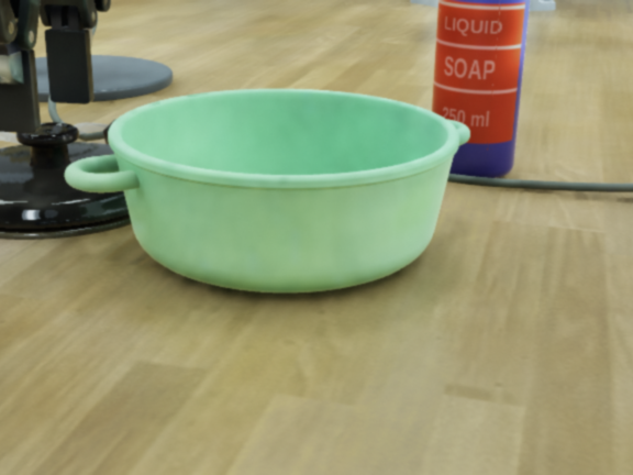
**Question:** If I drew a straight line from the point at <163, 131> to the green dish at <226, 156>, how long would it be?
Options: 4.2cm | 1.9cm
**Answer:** 4.2cm

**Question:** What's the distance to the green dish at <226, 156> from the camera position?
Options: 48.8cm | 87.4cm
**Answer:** 48.8cm

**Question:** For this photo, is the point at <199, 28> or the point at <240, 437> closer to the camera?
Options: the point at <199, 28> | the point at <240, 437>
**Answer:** the point at <240, 437>

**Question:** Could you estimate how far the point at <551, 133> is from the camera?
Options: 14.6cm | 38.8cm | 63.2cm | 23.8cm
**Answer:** 63.2cm

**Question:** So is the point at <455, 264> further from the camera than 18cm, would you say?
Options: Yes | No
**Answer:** Yes

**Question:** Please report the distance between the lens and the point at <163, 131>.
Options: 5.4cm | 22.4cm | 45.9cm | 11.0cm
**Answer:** 45.9cm

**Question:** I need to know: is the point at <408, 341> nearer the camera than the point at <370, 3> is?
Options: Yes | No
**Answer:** Yes

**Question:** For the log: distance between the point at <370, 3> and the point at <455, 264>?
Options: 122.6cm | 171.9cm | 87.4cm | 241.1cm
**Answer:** 87.4cm

